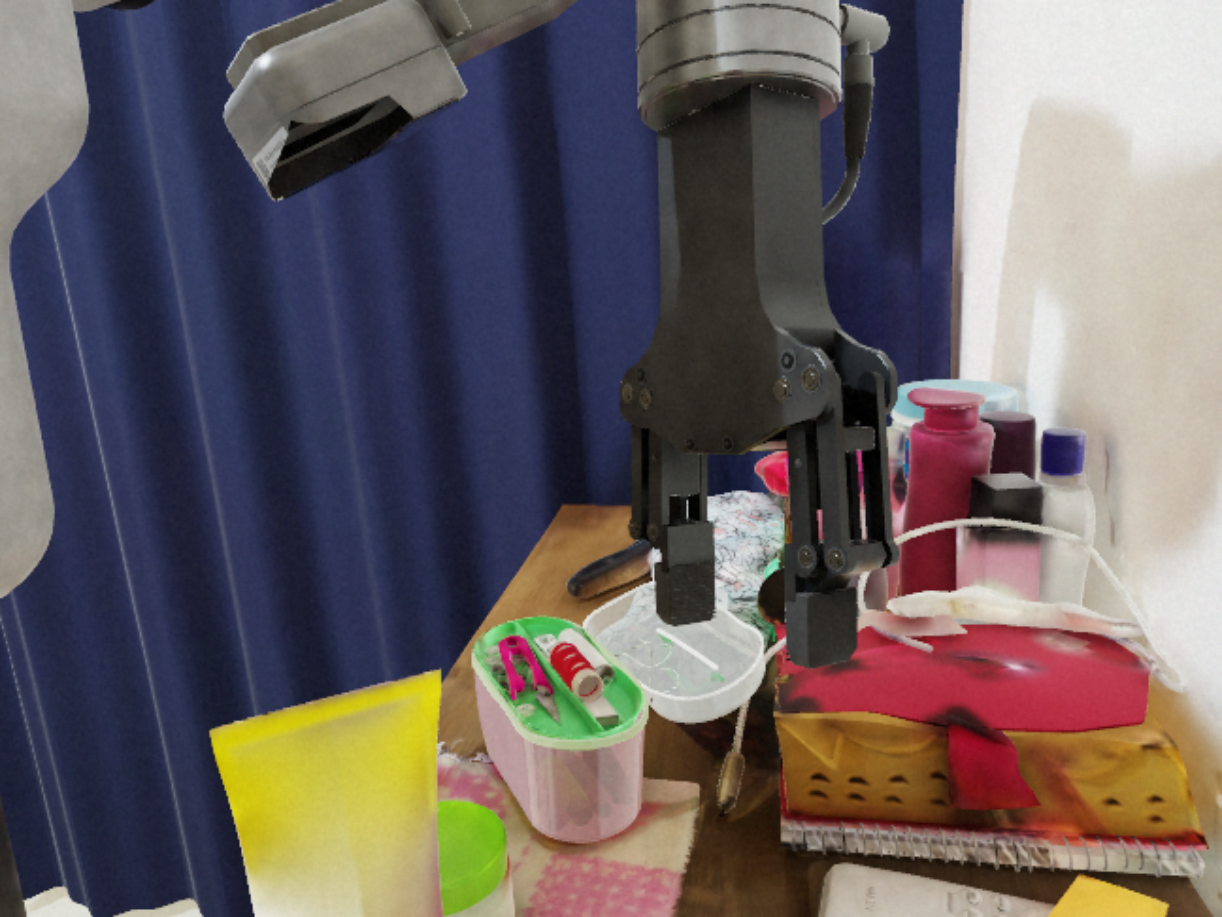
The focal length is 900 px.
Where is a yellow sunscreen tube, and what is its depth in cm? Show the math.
Location: (340, 876)
Edge pixels: (235, 821), (437, 816)
Span in pixels = sqrt((437 - 235)^2 + (821 - 816)^2) = 202 px
Real span: about 6.7 cm
Depth = focal length * real span / span in pixels = 900 * 6.7 / 202 = 29.9 cm
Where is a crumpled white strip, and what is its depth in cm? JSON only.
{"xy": [1000, 606], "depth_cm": 55.1}
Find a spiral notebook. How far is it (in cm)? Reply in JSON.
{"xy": [900, 840], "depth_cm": 46.3}
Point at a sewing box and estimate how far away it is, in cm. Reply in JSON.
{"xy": [555, 799], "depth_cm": 47.5}
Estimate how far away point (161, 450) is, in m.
1.248
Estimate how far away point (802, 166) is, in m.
0.241
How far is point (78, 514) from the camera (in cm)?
131.8
